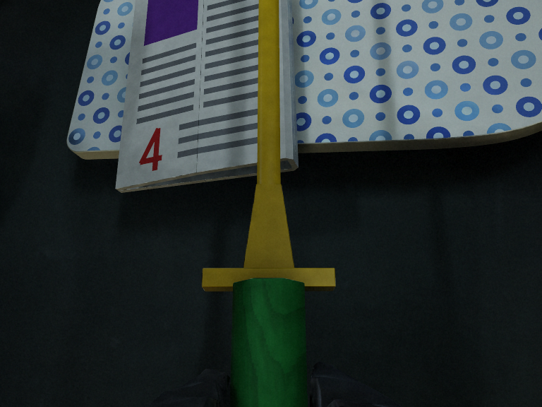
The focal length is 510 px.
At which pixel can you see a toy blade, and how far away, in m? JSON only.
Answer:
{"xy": [275, 373], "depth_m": 0.116}

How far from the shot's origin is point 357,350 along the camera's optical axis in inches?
8.78

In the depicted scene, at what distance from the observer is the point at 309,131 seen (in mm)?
224

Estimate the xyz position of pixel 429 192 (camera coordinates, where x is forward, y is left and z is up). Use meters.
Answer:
(0.239, -0.074, 0.005)

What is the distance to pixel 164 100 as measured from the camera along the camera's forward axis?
0.24 meters

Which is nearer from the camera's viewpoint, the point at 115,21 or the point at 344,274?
the point at 344,274

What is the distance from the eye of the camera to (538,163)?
9.05 inches

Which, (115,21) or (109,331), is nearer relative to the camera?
(109,331)

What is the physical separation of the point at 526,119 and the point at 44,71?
0.29 metres

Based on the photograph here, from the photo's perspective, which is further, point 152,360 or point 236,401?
point 152,360

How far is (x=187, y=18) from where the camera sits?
0.836 ft

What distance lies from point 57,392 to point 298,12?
223 millimetres

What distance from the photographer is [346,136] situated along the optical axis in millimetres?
219

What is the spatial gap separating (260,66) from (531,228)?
5.65 inches

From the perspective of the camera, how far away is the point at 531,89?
0.20 metres

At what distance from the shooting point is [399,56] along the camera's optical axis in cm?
22.6

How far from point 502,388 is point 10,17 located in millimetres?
381

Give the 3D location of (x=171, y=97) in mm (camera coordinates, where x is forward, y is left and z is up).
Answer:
(240, 47, 50)
